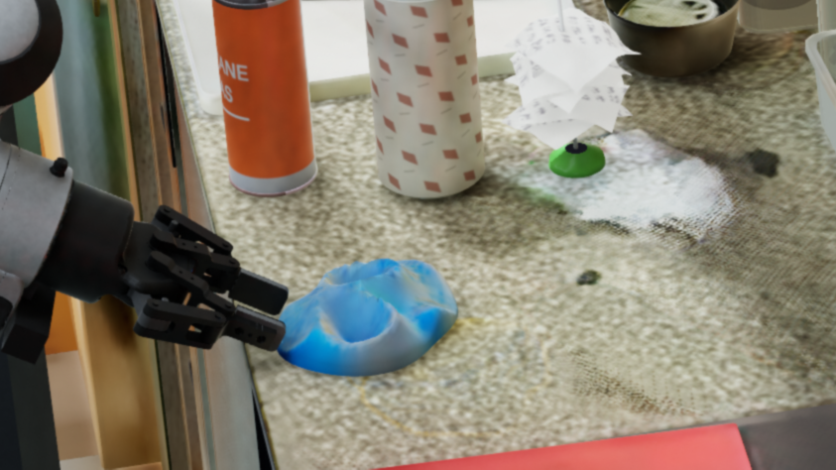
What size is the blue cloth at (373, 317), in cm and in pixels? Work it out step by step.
True span ≈ 12.2 cm
Opposite edges: (279, 317), (457, 317)
Span in pixels = 457 - 279 = 178 px
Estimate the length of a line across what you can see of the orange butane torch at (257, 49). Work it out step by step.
True span ≈ 6.3 cm
Opposite edges: (217, 53), (305, 45)
Span in pixels = sqrt((305 - 217)^2 + (53 - 45)^2) = 88 px
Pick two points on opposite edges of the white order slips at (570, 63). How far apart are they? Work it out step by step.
True span ≈ 9.0 cm
Opposite edges: (512, 38), (627, 88)
Span in pixels = sqrt((627 - 512)^2 + (88 - 38)^2) = 125 px
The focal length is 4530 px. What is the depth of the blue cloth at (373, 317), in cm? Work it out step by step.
Depth = focal length * true span / span in pixels = 4530 * 12.2 / 178 = 310.5 cm
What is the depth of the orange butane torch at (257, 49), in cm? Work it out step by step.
Depth = focal length * true span / span in pixels = 4530 * 6.3 / 88 = 324.3 cm
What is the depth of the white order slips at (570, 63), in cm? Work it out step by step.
Depth = focal length * true span / span in pixels = 4530 * 9.0 / 125 = 326.2 cm
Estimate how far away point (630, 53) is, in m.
3.247
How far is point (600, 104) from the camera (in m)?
3.258
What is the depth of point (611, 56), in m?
3.231
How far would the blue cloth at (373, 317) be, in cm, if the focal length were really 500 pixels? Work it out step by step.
Depth = focal length * true span / span in pixels = 500 * 12.2 / 178 = 34.3 cm
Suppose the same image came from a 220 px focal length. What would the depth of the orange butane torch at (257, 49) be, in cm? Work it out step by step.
Depth = focal length * true span / span in pixels = 220 * 6.3 / 88 = 15.8 cm
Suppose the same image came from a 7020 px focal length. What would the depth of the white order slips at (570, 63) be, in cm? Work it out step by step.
Depth = focal length * true span / span in pixels = 7020 * 9.0 / 125 = 505.4 cm
